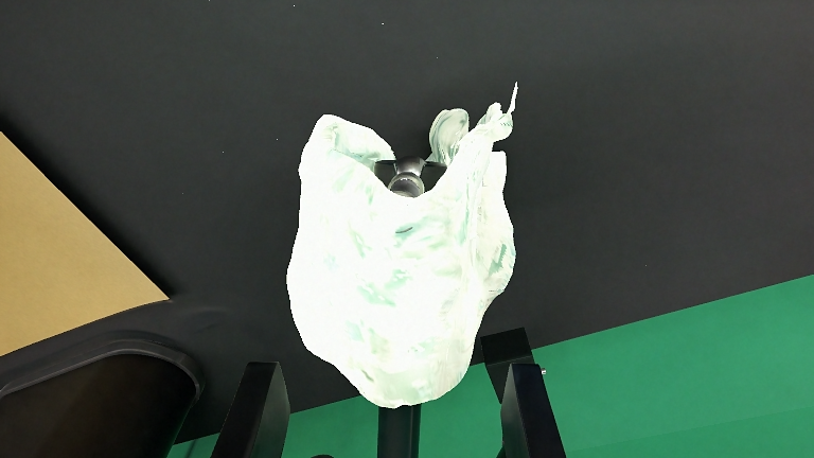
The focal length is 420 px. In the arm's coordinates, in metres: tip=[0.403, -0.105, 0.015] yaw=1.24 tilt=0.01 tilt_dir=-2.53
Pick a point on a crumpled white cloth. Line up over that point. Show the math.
Crumpled white cloth: at (404, 346)
Spot straight below the gripper: (397, 268)
Offset right in the image ≈ 0.002 m
Offset up in the image ≈ -0.040 m
Image right, in the arm's axes = (cos(yaw), sin(yaw)) = (cos(1.24), sin(1.24)) = (0.325, 0.946)
Image up, in the arm's axes = (-sin(yaw), cos(yaw)) = (-0.946, 0.325)
Move = offset right · image right + offset up · image up = 0.002 · (0.325, 0.946) + (-0.040) · (-0.946, 0.325) = (0.038, -0.011) m
Goal = tip + move = (0.403, -0.105) + (0.038, -0.011) = (0.441, -0.116) m
Distance to move = √(0.038² + (-0.011)²) = 0.040 m
Lined up before moving (within 0.02 m)? 0.040 ≥ 0.02, so no
